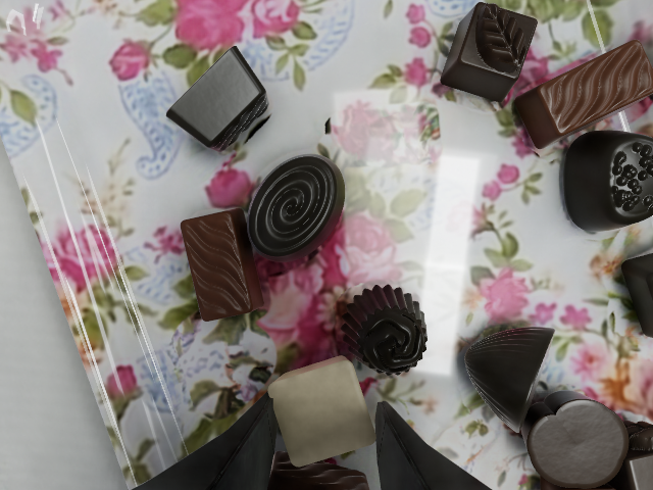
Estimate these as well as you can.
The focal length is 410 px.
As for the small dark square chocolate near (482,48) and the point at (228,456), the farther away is the small dark square chocolate near (482,48).
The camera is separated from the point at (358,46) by 5.4 in.
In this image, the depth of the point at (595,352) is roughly 5.5 in.
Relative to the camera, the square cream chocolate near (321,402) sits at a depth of 5.0 in.
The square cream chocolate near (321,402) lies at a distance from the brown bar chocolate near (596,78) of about 5.0 in.
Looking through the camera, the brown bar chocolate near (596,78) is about 4.8 in away.
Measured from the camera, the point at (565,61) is 5.4 in away.
